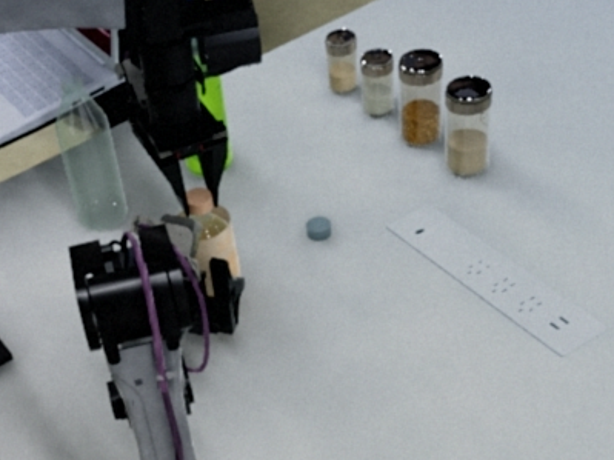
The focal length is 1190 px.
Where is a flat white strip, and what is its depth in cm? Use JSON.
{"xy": [447, 239], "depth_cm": 147.3}
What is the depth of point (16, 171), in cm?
304.6
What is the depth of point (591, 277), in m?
1.39
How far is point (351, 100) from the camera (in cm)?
171.9
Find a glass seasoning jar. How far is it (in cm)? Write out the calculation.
Position in the image: (468, 154)
Edge pixels: (444, 142), (489, 142)
Apparent span = 489 - 444 = 45 px
Physical span ≈ 5.5 cm
Depth = focal length × physical span / apparent span = 1190 × 5.5 / 45 = 145.4 cm
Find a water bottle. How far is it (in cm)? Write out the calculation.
Position in the image: (90, 166)
Edge pixels: (69, 75), (107, 228)
Apparent span = √((107 - 69)² + (228 - 75)²) = 158 px
Physical span ≈ 21.4 cm
Depth = focal length × physical span / apparent span = 1190 × 21.4 / 158 = 161.2 cm
